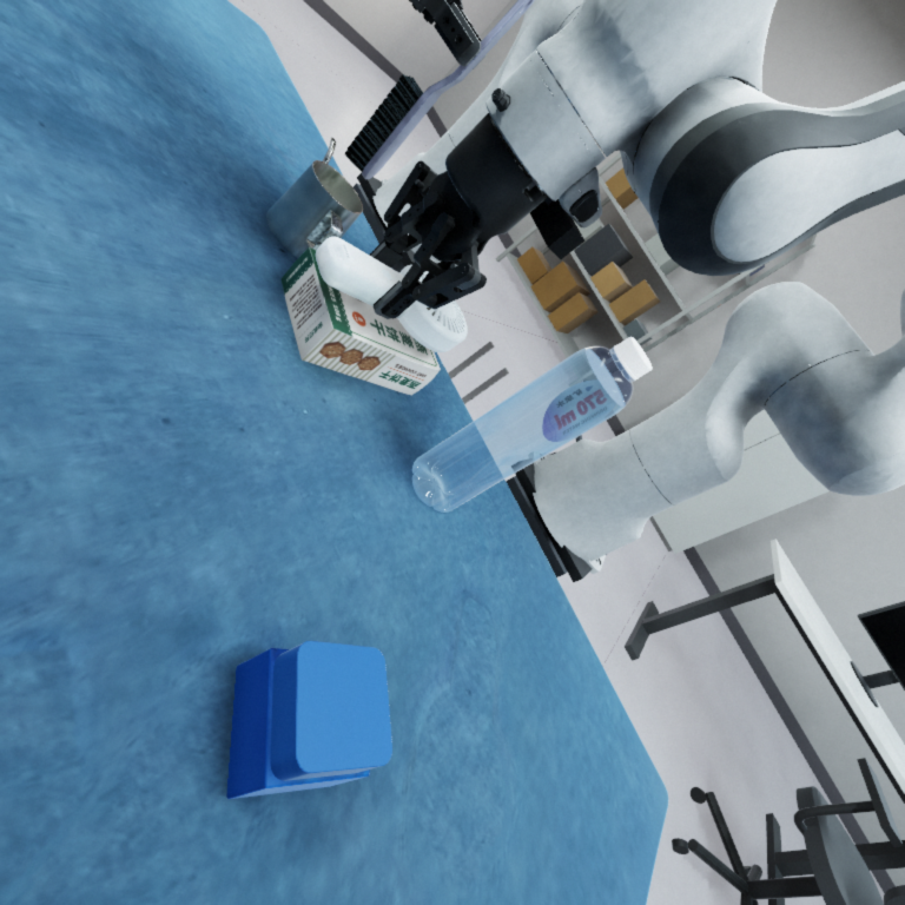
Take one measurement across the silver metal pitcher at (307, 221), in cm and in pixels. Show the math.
Real size ≈ 10.0 cm
Endpoints: (285, 247), (344, 178)
Size in pixels = √((344 − 285)² + (247 − 178)²) = 91 px
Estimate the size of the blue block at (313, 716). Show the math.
Real size ≈ 8.0 cm
Endpoints: (232, 723), (388, 710)
Size in pixels = √((388 − 232)² + (723 − 710)²) = 157 px
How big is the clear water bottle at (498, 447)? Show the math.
Real size ≈ 21.5 cm
Endpoints: (420, 500), (622, 365)
Size in pixels = √((622 − 420)² + (500 − 365)²) = 243 px
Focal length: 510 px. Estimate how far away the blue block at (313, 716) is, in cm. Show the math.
Distance = focal length × real size / size in pixels = 510 × 8.0 / 157 = 26.0 cm
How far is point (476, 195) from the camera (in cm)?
38.4
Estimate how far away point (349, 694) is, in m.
0.26
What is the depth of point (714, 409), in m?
0.57
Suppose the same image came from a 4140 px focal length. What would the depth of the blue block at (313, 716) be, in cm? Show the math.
Distance = focal length × real size / size in pixels = 4140 × 8.0 / 157 = 211.0 cm
